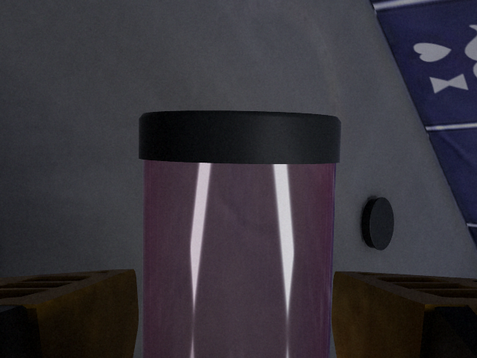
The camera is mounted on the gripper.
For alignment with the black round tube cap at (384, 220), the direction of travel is right.
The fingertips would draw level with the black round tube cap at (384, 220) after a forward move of 27.2 cm.
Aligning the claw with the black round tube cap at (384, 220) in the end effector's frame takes 11.6 cm right and 7.2 cm down.
